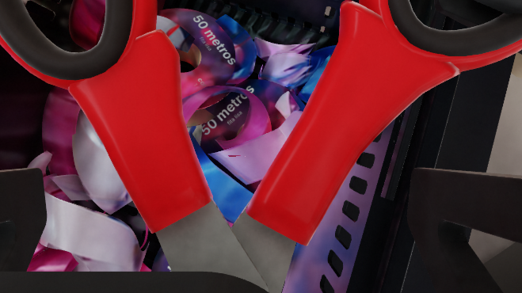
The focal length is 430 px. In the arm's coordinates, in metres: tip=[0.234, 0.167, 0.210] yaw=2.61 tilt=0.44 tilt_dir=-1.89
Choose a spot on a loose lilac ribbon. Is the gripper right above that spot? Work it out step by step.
Loose lilac ribbon: at (264, 143)
Where the gripper would land: (258, 179)
Gap right in the image ~ 0.005 m
Gap up in the image ~ 0.029 m
Image right, in the arm's axes = (cos(yaw), sin(yaw)) = (cos(2.61), sin(2.61)) = (-0.862, 0.507)
Image up, in the arm's axes = (-sin(yaw), cos(yaw)) = (-0.507, -0.862)
Move = gap right * image right + gap up * image up = 0.005 * (-0.862, 0.507) + 0.029 * (-0.507, -0.862) = (-0.019, -0.022) m
Goal = tip + move = (0.234, 0.167) + (-0.019, -0.022) = (0.215, 0.145) m
Distance to move = sqrt((-0.019)**2 + (-0.022)**2) = 0.029 m
Lined up (within 0.02 m)? 0.029 >= 0.02, so no
